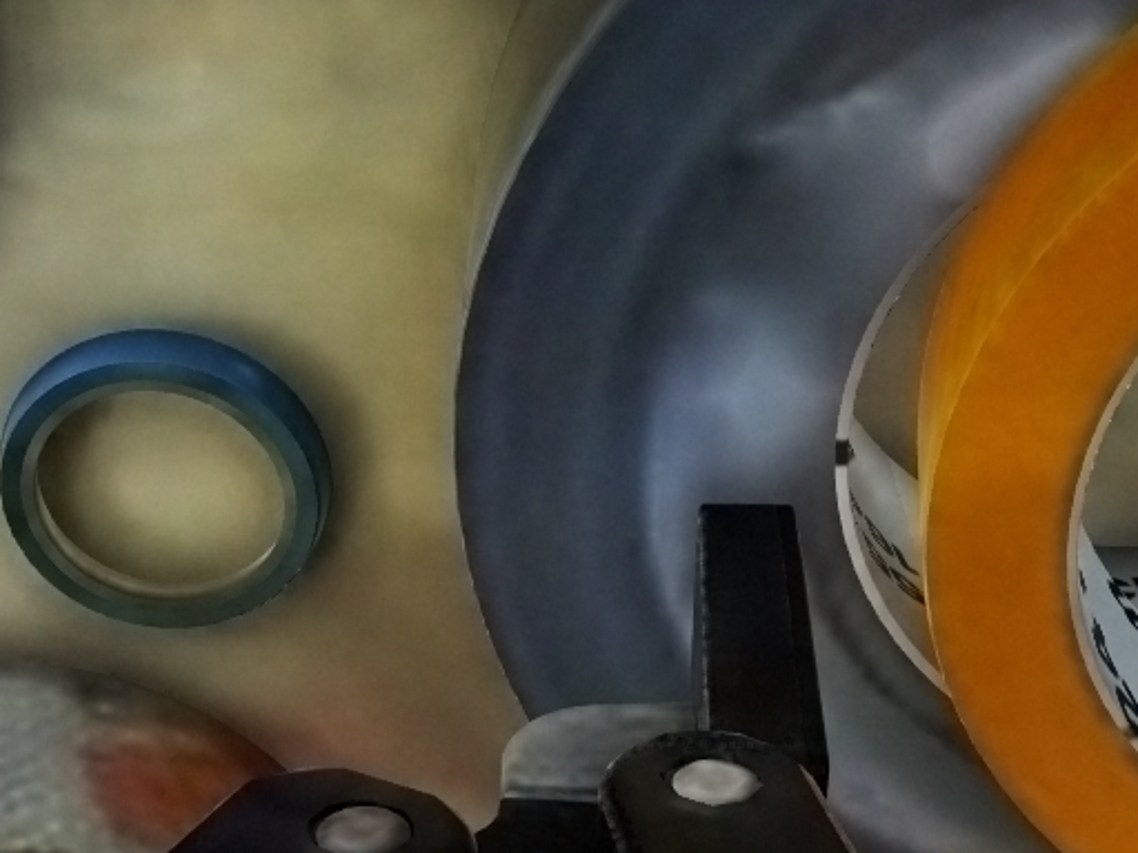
check: width of the small blue ring < 5 cm?
Yes.
How far does the camera sit from the small blue ring? Report lengths in centimeters.
26.3 cm.
depth of the orange tape roll at pixel x=1090, y=214
Report lengths in centimeters.
18.3 cm.
